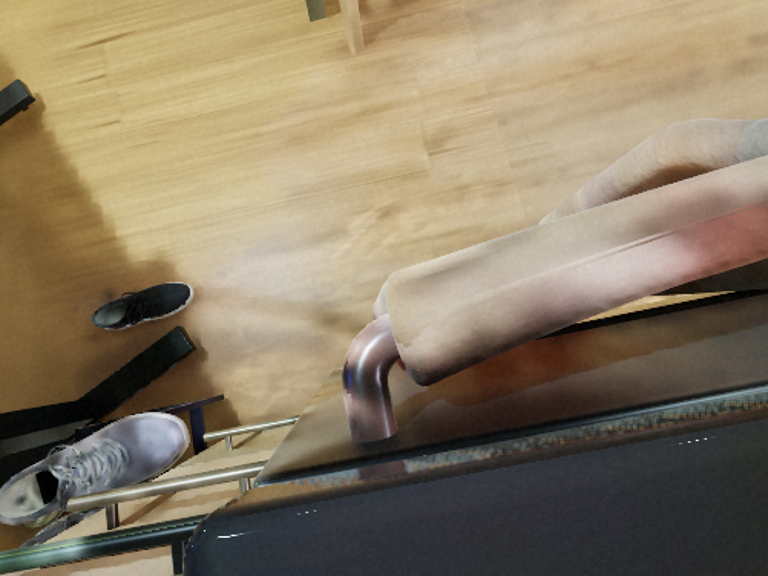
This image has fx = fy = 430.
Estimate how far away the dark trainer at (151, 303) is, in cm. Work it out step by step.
True size ≈ 24.4 cm
Edges: (92, 320), (193, 291)
Apparent size = √((193 - 92)² + (320 - 291)²) = 105 px
Depth = focal length × true size / apparent size = 430 × 24.4 / 105 = 99.9 cm
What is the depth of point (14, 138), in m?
1.22
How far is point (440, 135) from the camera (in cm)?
110.4
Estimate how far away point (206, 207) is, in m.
1.13
